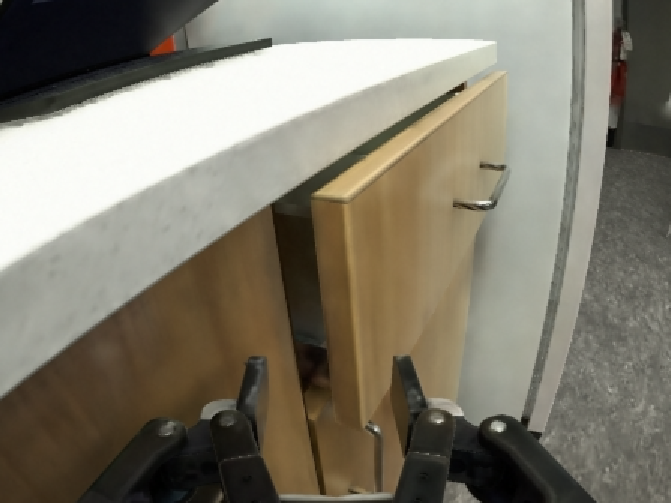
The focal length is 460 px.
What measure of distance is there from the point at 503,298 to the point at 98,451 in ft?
2.40

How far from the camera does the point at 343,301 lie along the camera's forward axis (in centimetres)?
21.8

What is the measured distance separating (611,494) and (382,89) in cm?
104.5

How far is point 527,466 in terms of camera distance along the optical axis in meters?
0.11

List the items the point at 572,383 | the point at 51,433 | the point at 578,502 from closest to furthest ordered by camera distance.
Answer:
the point at 578,502
the point at 51,433
the point at 572,383

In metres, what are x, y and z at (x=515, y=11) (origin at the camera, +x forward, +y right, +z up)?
(0.543, 0.248, 0.328)

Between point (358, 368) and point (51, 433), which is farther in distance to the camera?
point (358, 368)

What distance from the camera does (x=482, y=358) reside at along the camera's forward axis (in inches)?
33.27

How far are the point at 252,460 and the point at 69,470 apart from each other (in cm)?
7.3

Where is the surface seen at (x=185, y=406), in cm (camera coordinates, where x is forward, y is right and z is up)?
(17.5, -6.1, -6.3)

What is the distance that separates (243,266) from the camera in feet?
0.64

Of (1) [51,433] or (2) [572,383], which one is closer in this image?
(1) [51,433]

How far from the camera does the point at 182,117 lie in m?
0.19

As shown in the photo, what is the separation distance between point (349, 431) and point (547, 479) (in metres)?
0.26

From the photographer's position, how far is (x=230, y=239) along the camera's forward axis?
0.18 metres

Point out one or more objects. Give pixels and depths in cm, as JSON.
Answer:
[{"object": "white panel", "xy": [584, 125], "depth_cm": 57.1}, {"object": "black laptop", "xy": [39, 74], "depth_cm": 43.5}]

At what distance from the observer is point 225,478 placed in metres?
0.10

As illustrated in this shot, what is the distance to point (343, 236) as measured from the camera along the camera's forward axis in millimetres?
200
